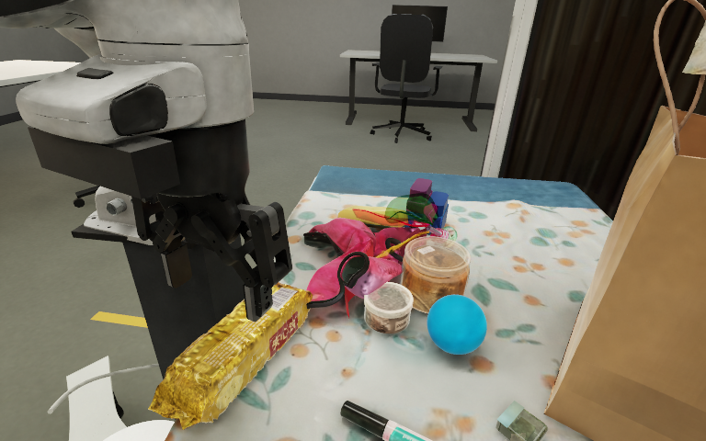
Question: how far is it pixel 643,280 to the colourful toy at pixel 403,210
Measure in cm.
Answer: 28.7

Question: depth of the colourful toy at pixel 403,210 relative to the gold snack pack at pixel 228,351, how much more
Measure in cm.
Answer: 16.5

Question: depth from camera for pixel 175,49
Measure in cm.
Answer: 20.9

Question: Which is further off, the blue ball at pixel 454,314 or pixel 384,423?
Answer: blue ball at pixel 454,314

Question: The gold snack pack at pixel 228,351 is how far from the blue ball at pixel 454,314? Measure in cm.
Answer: 22.4

